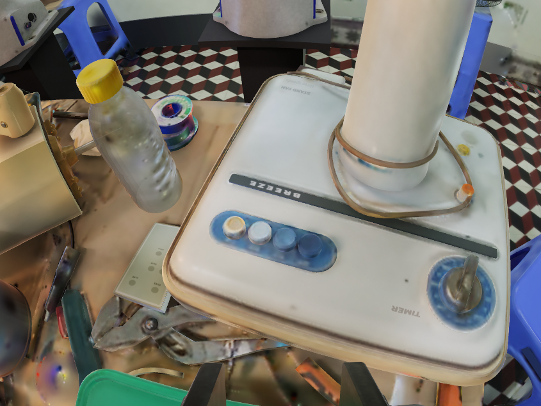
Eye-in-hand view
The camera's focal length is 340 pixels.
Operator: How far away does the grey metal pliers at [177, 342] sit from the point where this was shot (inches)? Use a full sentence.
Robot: The range from the camera to the grey metal pliers at [177, 342] is 9.9 in.
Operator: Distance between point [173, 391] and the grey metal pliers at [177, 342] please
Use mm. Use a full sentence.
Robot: As the crow flies, point [173, 391] to the grey metal pliers at [177, 342] is 73 mm.
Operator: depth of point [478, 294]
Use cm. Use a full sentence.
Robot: Along the camera's viewing axis, point [478, 294] is 20.7 cm out.
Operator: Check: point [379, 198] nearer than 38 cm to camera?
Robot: yes
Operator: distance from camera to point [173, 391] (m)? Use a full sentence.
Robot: Measured from the camera, point [173, 391] is 0.180 m away.
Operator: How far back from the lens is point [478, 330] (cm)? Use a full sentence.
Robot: The range from the camera to point [478, 330] is 20.2 cm.
